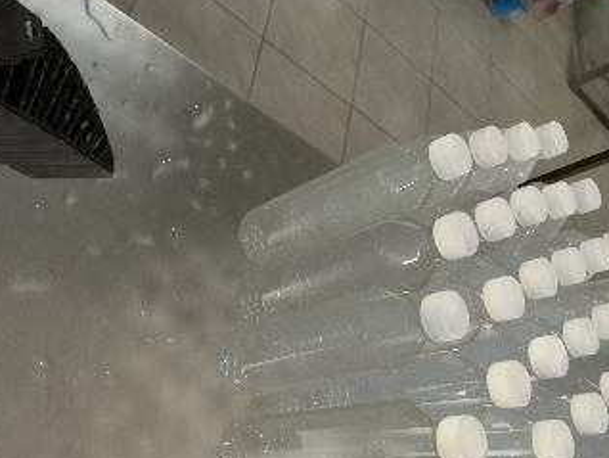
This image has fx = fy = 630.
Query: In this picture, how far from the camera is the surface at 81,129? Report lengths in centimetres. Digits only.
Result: 16
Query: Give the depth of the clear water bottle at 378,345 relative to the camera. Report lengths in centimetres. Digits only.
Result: 39
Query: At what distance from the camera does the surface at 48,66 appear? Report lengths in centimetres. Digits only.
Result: 15
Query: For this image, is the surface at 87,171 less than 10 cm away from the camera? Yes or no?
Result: No
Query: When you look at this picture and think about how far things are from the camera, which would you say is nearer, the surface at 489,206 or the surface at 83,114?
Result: surface at 83,114
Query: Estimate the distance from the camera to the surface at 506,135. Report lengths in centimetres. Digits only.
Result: 52
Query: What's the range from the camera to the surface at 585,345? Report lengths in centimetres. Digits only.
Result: 48
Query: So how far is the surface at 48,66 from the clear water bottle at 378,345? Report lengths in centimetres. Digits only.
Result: 28
